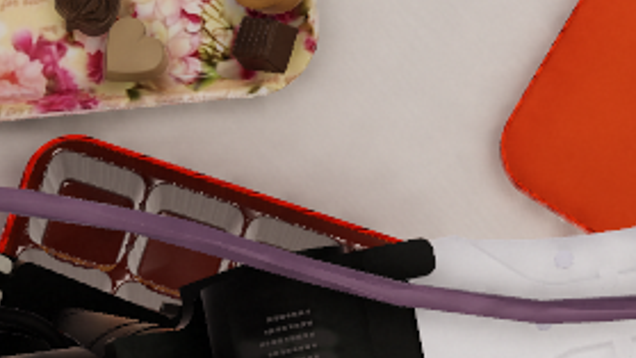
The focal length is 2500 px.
Depth of the dark crown chocolate at [90, 7] from the viewer? [mm] Number only.

1072

Which has the larger depth value, point [272, 185] or point [137, 217]?

point [272, 185]

Point [443, 144] is how far from the camera? [mm] Number only.

1089

What distance is the beige heart chocolate at [140, 53] from the camera at? [mm] Number only.

1066

Give the depth of the dark ribbed chocolate at [267, 39] relative to the camera. [mm] Number only.

1062

Tell me how far it is between the dark crown chocolate at [90, 7] and the dark ribbed chocolate at [267, 39]. [mm] Number only.

78

Does point [616, 10] lie beyond 600 mm of the camera?

yes

Can you measure the beige heart chocolate at [140, 53] to point [137, 217]? [mm] Number only.

375

